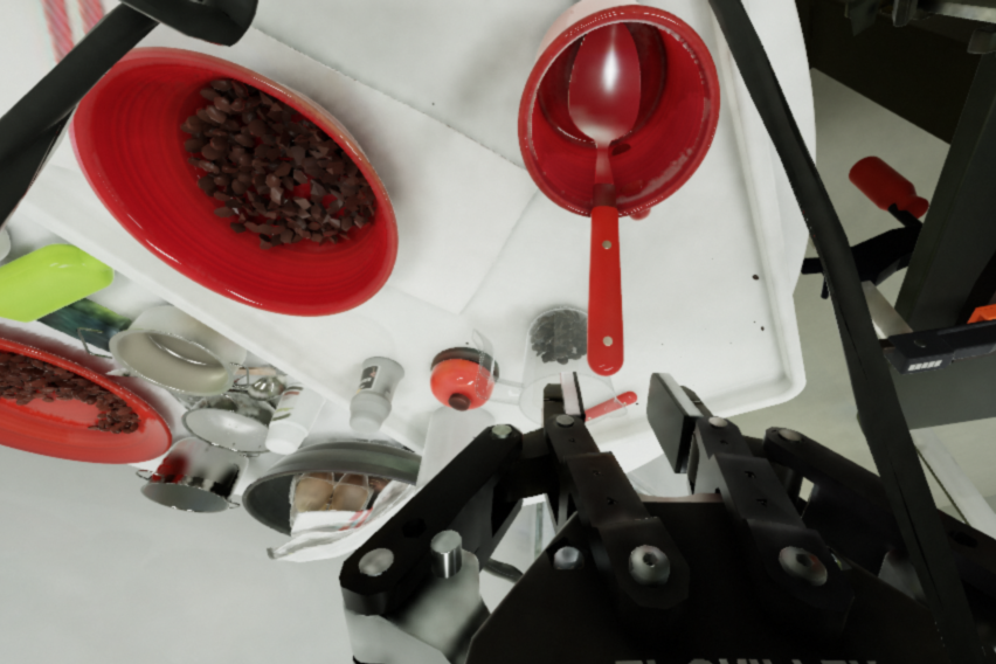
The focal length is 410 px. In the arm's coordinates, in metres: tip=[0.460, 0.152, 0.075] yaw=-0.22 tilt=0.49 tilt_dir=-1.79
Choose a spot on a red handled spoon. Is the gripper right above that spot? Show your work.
Red handled spoon: pixel (604, 115)
Going straight down, the gripper lands at: (602, 331)
Error right in the picture ≈ 0.006 m
Error up in the picture ≈ 0.055 m
Picture right, in the arm's axes = (cos(yaw), sin(yaw)) = (cos(-0.22), sin(-0.22)) = (0.976, -0.218)
Picture up, in the arm's axes = (-sin(yaw), cos(yaw)) = (0.218, 0.976)
Move = error right × picture right + error up × picture up = 0.006 × (0.976, -0.218) + 0.055 × (0.218, 0.976) = (0.018, 0.052) m
Goal = tip + move = (0.460, 0.152) + (0.018, 0.052) = (0.478, 0.204) m
Length of the move = √(0.018² + 0.052²) = 0.055 m
Lined up (within 0.02 m)? 0.055 ≥ 0.02, so no
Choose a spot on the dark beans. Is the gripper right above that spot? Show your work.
Dark beans: pixel (298, 219)
Going straight down, the gripper lands at: (602, 331)
Error right in the picture ≈ -0.201 m
Error up in the picture ≈ -0.023 m, after correcting for the viewing angle (in raw pixels, the point is above the landing spot)
Picture right, in the arm's axes = (cos(yaw), sin(yaw)) = (cos(-0.22), sin(-0.22)) = (0.976, -0.218)
Picture up, in the arm's axes = (-sin(yaw), cos(yaw)) = (0.218, 0.976)
Move = error right × picture right + error up × picture up = -0.201 × (0.976, -0.218) + (-0.023) × (0.218, 0.976) = (-0.201, 0.021) m
Goal = tip + move = (0.460, 0.152) + (-0.201, 0.021) = (0.259, 0.173) m
Length of the move = √((-0.201)² + 0.021²) = 0.202 m
Lined up (within 0.02 m)? 0.202 ≥ 0.02, so no
